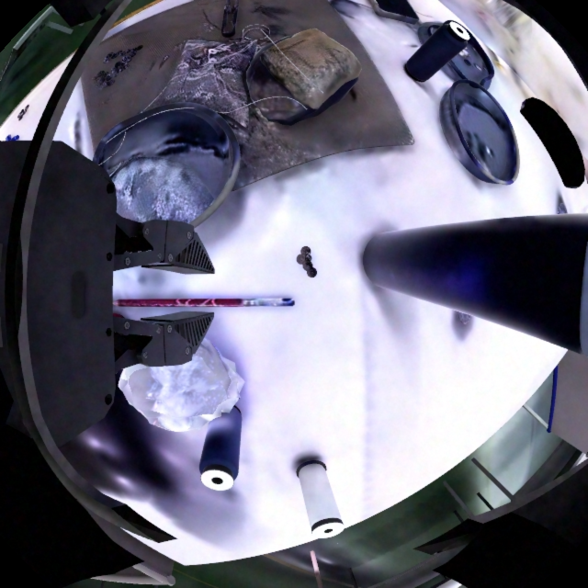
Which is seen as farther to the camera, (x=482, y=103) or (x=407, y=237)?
(x=482, y=103)

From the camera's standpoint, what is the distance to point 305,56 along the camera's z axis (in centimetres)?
17.3

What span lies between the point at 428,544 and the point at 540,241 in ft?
0.389

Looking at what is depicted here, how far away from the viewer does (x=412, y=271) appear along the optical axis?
6.88 inches

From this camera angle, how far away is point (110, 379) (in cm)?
6.8

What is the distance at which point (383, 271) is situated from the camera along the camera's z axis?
223mm

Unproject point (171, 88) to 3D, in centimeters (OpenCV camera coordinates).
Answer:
(-13.6, -22.8, 20.5)

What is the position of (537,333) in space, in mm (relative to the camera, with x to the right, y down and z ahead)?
(109, 18, 81)

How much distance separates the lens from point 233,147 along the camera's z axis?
0.206m

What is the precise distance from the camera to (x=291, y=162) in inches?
9.54

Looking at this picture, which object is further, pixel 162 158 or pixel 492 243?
pixel 162 158

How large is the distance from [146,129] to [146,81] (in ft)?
0.245

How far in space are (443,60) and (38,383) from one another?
409 mm

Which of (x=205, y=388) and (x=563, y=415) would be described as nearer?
(x=205, y=388)

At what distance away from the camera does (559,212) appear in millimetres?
305

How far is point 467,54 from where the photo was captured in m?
0.236

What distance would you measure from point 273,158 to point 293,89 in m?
0.074
